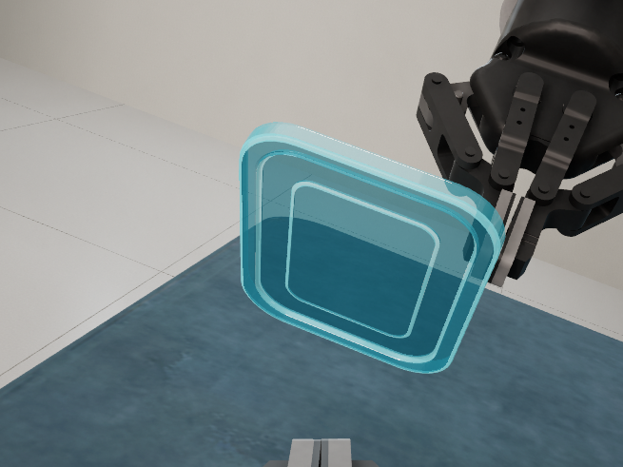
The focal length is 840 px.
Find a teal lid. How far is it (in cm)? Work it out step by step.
Pixel: (313, 233)
Edges: (239, 200), (480, 296)
Apparent span = √((480 - 239)² + (296 - 200)²) = 259 px
Physical span ≈ 11.7 cm
Distance = focal length × physical span / apparent span = 840 × 11.7 / 259 = 37.9 cm
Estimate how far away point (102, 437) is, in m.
0.460
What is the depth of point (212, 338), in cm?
59.9
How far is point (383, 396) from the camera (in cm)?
59.7
